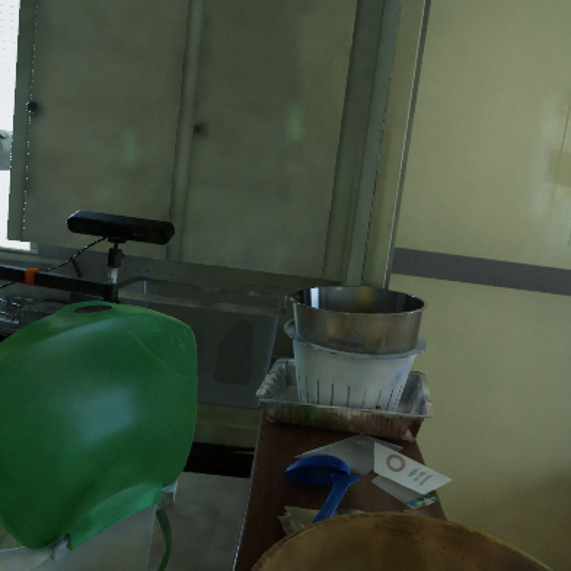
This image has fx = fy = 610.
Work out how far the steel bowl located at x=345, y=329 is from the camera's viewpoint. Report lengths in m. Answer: approx. 1.00 m
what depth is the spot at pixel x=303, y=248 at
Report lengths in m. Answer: approx. 1.65 m
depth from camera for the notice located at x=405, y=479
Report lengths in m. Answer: approx. 0.89 m
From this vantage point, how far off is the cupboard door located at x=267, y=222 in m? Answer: approx. 1.64 m
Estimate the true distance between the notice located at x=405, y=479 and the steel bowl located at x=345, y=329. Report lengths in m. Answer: approx. 0.25 m
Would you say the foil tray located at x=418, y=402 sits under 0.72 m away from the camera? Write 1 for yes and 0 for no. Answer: 0
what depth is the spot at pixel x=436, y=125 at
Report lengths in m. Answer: approx. 2.07 m
